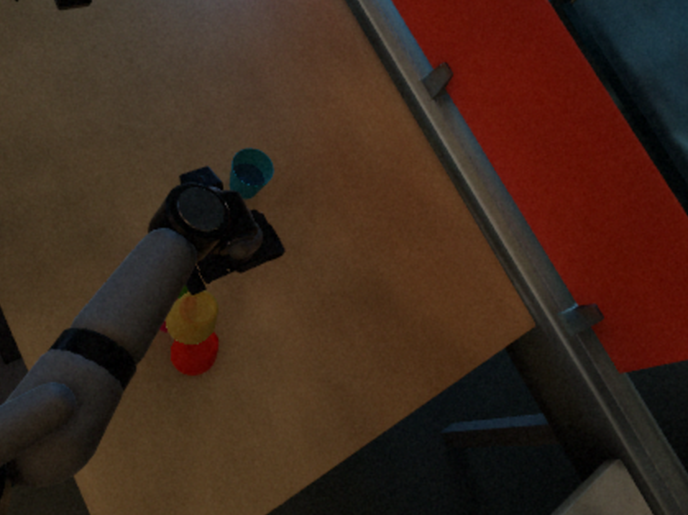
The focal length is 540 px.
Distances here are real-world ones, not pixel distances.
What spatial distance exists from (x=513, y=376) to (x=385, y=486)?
0.664m

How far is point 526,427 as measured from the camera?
1482 millimetres

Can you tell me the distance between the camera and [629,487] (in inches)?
45.73

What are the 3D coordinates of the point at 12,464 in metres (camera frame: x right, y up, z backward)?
(-0.215, -0.135, -0.355)

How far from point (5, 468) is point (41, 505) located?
1.275 m

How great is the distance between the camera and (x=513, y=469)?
1.928 meters

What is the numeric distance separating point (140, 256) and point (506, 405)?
5.932ft

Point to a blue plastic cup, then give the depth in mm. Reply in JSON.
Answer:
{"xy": [250, 161], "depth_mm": 1033}

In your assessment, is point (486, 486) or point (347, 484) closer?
point (347, 484)

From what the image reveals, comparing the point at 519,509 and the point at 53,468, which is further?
the point at 519,509

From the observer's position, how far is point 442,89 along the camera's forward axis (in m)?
1.247

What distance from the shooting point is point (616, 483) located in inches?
45.39

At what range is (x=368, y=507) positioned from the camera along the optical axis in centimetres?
169.3

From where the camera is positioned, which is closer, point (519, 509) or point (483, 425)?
point (483, 425)

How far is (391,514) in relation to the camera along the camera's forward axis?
1.714m

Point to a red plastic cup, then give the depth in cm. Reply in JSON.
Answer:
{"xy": [188, 364], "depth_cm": 86.5}

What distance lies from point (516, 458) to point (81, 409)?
1866mm

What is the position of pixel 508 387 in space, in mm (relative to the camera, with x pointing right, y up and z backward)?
(616, -487, -2032)

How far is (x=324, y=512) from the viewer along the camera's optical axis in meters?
1.638
